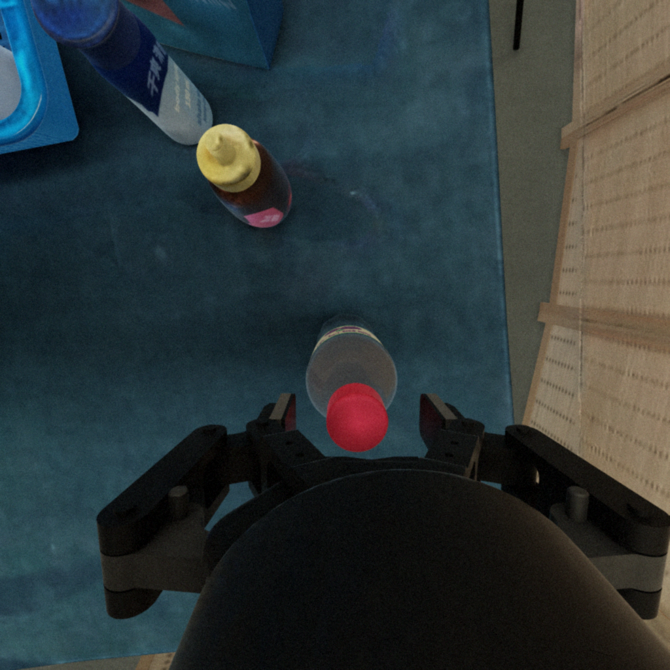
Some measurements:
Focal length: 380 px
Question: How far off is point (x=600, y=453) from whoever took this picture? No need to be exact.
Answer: In this image, the depth of point (x=600, y=453) is roughly 83 cm.

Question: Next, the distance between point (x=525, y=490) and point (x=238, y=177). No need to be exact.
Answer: Going straight from point (x=525, y=490) to point (x=238, y=177) covers 24 cm.

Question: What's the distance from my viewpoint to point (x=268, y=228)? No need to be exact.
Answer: Relative to the camera, point (x=268, y=228) sits at a depth of 40 cm.

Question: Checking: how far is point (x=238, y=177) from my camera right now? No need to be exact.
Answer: Point (x=238, y=177) lies at roughly 25 cm from the camera.

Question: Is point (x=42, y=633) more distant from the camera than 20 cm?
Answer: yes

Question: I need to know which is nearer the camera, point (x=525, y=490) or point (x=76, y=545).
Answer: Of point (x=525, y=490) and point (x=76, y=545), the shallower in depth is point (x=525, y=490).

